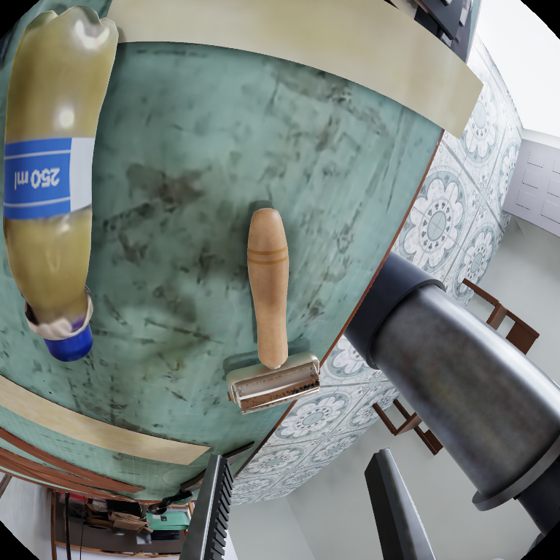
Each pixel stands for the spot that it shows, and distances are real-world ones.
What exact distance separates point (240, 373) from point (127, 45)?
8.89 inches

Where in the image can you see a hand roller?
(263, 254)

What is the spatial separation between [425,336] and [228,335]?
23.3 cm

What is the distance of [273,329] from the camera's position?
6.37 inches

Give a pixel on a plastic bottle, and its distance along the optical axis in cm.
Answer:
[37, 130], 5.1 cm

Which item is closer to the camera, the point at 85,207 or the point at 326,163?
the point at 85,207

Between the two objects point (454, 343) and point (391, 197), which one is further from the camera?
point (454, 343)

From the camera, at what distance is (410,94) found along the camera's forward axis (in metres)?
0.129

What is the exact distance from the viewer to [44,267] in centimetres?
7.4

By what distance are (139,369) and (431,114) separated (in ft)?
1.000

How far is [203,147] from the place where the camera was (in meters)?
0.118

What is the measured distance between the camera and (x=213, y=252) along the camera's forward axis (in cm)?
15.0

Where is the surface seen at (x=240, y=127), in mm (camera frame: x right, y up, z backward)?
(-21, 83, -119)

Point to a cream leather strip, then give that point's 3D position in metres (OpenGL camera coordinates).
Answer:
(100,430), at (-0.187, -0.157, -0.186)

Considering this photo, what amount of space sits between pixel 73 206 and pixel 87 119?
3.7cm

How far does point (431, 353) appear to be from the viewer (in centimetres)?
25.3

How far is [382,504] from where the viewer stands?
0.066m

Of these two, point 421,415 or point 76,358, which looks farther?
point 421,415

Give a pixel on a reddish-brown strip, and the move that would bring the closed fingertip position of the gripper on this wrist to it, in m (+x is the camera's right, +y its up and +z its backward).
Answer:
(102, 493), offset (-0.322, -0.295, -0.159)

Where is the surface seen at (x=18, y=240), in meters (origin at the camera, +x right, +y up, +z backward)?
(-0.106, 0.016, -0.063)

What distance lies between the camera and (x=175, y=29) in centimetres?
7.5
